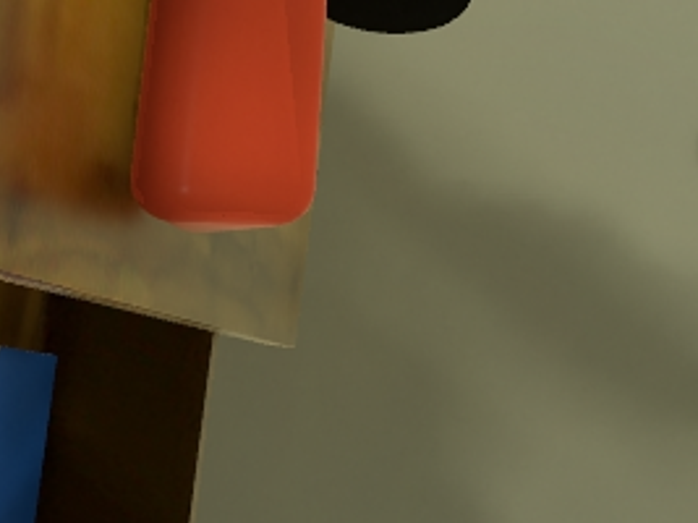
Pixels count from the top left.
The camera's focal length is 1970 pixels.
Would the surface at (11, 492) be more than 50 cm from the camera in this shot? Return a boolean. true
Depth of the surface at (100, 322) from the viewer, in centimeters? 97.9 cm
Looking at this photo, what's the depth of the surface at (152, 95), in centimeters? 59.0 cm
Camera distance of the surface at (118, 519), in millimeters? 971 mm
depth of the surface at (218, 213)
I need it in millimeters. 599 mm
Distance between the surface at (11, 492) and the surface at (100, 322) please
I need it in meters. 0.106 m
